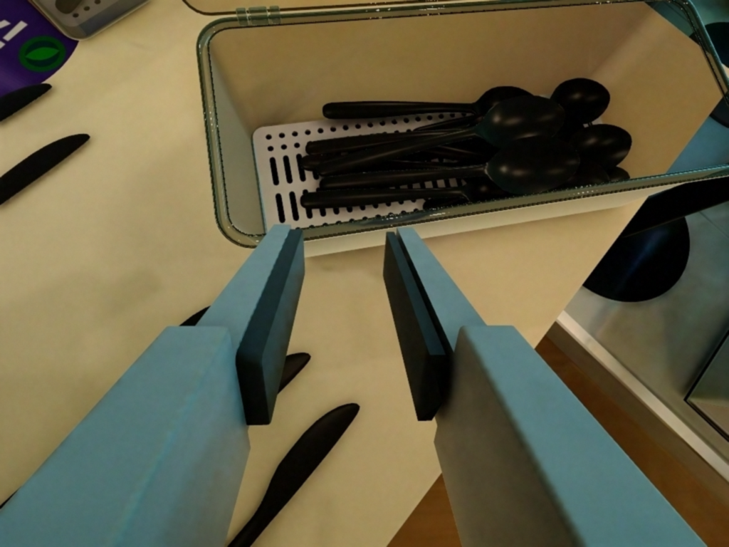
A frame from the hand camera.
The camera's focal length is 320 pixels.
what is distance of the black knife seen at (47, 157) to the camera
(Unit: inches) 7.4
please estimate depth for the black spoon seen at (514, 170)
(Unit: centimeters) 18.3
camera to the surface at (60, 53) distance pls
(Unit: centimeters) 20.4
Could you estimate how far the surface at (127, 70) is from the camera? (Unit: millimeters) 207
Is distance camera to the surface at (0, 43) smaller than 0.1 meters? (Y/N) N
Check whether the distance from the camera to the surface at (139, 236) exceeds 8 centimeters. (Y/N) Y
